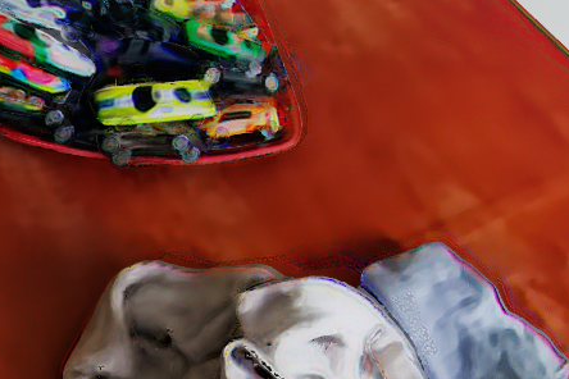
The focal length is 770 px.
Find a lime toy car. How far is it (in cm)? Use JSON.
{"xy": [187, 103], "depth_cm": 45.8}
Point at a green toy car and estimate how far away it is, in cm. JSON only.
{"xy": [254, 59], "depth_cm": 51.3}
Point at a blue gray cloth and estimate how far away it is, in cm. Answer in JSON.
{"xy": [486, 352], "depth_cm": 46.0}
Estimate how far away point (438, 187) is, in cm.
56.7
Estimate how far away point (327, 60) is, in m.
0.619
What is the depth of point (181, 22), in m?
0.552
